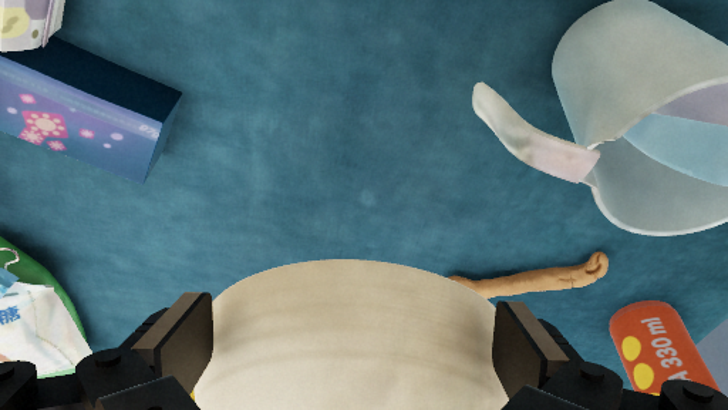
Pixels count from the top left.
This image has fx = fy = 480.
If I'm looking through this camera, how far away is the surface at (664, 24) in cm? Maybe 21.6 cm.
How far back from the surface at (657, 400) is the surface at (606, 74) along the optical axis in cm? Something like 11.2 cm.
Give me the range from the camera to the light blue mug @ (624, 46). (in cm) I'd estimate 21.5 cm.
